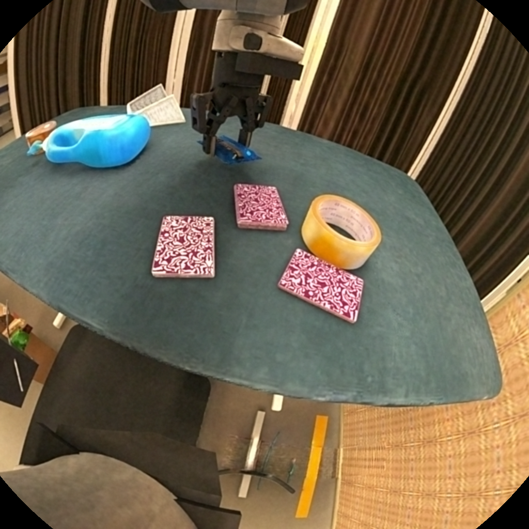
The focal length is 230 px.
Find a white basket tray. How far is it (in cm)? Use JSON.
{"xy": [168, 109], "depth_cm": 47.8}
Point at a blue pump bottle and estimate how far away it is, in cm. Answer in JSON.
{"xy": [123, 133], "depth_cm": 29.0}
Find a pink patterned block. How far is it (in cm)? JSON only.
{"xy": [172, 255], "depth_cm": 23.0}
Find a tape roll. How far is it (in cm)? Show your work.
Position in the image: (329, 251)
Edges: (306, 215), (374, 249)
Size in the image = √((374 - 306)² + (249 - 215)²) = 76 px
Actual size ≈ 9.1 cm
Distance = focal length · actual size / size in the image = 230 · 9.1 / 76 = 27.5 cm
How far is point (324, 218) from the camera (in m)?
0.324
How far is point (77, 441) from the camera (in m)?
0.100
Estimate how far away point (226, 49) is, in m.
0.202
